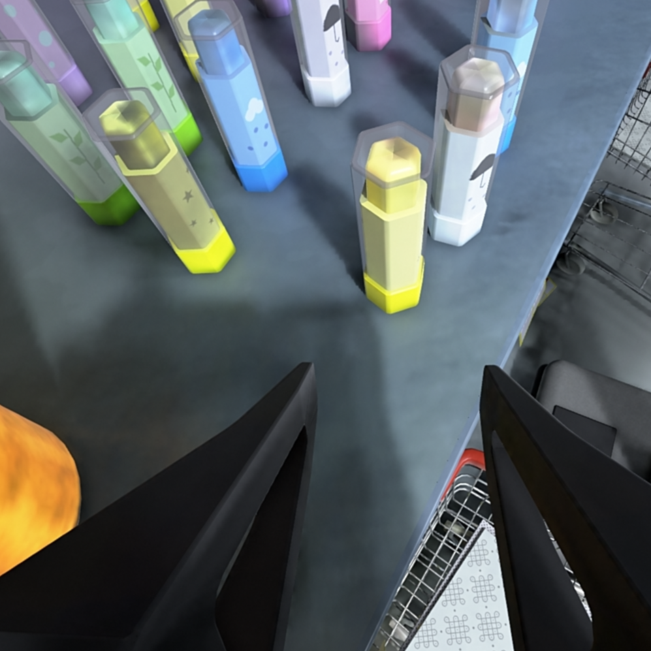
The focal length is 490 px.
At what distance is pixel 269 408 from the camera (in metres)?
0.090

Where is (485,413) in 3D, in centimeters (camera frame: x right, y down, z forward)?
(3.6, 2.0, 10.9)

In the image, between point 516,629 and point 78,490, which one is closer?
point 516,629

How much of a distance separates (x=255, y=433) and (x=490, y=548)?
855 millimetres

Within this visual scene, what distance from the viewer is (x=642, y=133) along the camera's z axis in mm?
1113

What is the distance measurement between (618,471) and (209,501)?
0.177 ft

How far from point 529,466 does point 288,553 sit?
0.049m

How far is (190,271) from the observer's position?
0.206 m

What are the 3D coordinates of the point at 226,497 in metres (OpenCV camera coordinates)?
(-0.012, 0.022, 0.065)

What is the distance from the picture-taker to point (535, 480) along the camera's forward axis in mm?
75

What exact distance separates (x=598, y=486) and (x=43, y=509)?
0.148 m

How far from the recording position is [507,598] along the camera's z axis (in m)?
0.095

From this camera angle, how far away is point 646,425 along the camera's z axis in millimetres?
1148

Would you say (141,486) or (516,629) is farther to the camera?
(516,629)

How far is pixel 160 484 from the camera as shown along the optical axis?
68 millimetres

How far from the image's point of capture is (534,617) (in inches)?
3.40

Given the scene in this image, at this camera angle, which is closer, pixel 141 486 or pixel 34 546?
pixel 141 486
